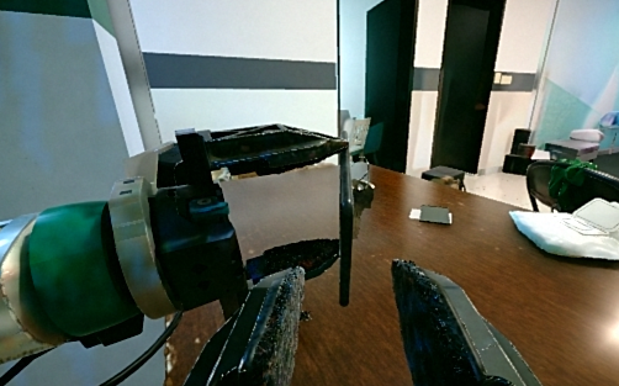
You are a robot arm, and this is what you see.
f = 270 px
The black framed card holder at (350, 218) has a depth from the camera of 4.3 inches.
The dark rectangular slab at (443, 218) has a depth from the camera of 21.6 inches.
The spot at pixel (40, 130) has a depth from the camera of 18.2 inches.
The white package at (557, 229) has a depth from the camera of 16.6 inches.
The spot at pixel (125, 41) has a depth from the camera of 33.2 inches.
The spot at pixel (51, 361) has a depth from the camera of 22.0 inches.
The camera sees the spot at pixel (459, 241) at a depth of 18.3 inches.
